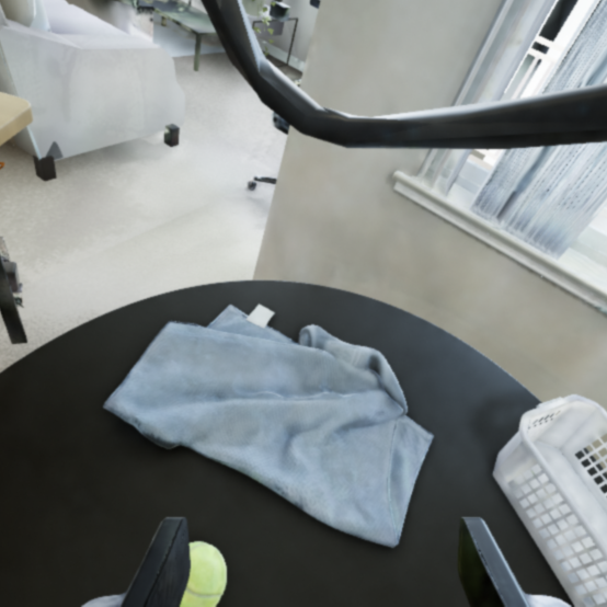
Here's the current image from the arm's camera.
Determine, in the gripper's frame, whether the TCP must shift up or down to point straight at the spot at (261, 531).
down
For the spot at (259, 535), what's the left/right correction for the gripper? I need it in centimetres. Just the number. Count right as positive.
-7.4
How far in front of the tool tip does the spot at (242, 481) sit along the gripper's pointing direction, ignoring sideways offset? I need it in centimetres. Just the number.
36.8
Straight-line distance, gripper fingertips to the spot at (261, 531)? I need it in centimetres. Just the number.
43.2
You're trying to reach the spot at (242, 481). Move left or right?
left
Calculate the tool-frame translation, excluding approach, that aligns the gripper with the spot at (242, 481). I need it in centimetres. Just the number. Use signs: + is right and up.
[-10.1, -23.5]
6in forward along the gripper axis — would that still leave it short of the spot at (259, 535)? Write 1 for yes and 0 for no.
1
